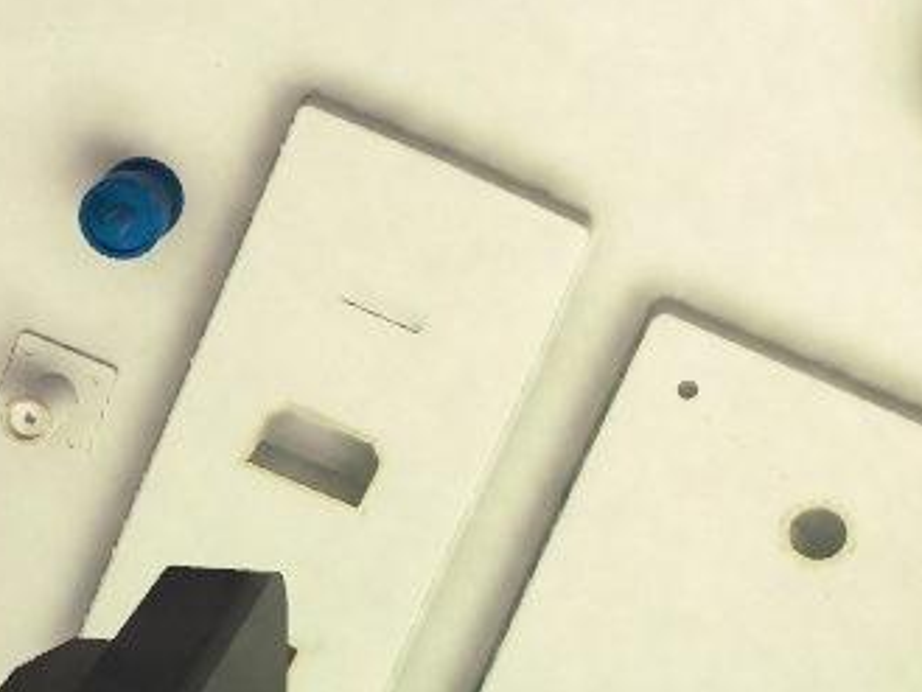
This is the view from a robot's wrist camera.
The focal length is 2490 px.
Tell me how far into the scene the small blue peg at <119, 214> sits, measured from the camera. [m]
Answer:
Close to 0.39 m.
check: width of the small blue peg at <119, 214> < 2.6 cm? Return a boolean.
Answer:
true
